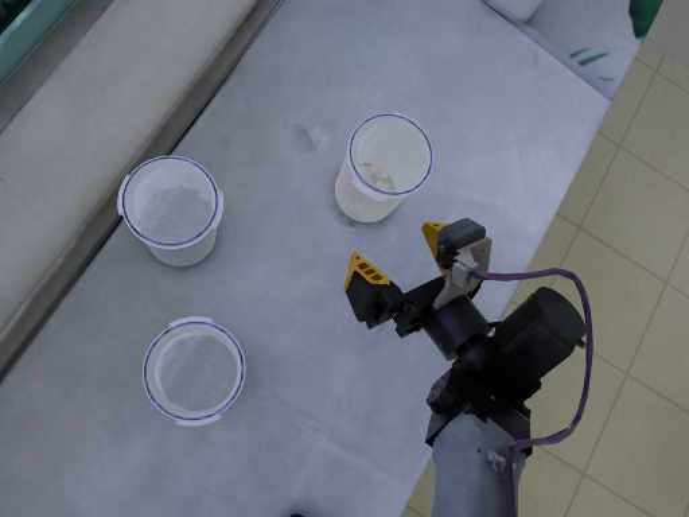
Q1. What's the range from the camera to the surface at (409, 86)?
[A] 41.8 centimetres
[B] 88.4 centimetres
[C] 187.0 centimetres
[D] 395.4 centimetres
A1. [B]

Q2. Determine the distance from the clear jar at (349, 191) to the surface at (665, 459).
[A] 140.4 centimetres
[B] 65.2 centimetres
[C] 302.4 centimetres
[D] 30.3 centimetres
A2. [A]

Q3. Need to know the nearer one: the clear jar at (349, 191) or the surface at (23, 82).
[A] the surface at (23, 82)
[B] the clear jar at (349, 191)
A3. [A]

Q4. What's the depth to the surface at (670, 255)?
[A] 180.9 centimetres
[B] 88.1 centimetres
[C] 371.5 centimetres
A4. [A]

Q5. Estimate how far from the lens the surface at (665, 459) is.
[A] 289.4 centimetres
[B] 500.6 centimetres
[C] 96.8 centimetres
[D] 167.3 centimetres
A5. [D]

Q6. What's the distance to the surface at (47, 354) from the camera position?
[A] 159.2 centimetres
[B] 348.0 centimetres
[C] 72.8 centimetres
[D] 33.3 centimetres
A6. [C]

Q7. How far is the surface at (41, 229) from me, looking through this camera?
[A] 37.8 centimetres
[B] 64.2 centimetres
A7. [B]

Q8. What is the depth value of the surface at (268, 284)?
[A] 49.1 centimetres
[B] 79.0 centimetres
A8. [B]

